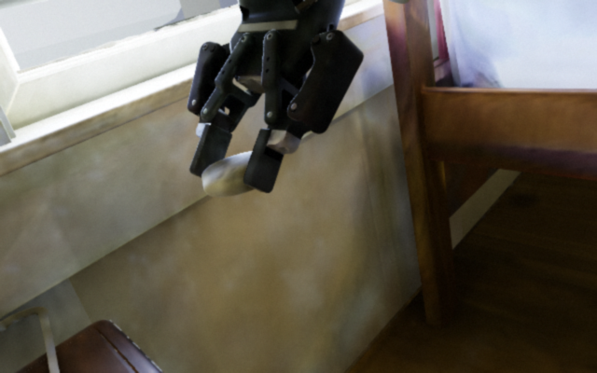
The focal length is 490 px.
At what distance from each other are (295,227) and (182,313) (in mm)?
241

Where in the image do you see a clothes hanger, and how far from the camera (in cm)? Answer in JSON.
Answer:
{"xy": [6, 324], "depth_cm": 46.9}

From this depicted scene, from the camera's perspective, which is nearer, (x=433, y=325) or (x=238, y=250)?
(x=238, y=250)

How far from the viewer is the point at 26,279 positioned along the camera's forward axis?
1.677 ft

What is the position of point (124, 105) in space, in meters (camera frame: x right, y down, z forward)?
(-0.191, -0.089, 0.534)

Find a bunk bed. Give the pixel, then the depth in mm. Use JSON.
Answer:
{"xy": [507, 119], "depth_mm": 762}

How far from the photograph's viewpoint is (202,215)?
2.247 ft

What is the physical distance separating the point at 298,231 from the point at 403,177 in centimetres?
33.3

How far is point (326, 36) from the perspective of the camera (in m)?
0.29

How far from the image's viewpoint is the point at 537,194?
1.46m

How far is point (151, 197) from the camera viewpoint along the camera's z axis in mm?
604

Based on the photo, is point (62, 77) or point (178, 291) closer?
point (62, 77)

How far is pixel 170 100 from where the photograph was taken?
0.57 m

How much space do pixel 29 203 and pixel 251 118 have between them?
31.2 cm

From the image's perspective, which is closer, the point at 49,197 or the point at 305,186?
the point at 49,197

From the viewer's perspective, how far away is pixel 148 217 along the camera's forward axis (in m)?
0.60

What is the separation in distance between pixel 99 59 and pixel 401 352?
811mm

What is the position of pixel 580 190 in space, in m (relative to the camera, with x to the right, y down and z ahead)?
(0.828, 0.012, 1.428)

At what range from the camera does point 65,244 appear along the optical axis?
1.758 ft
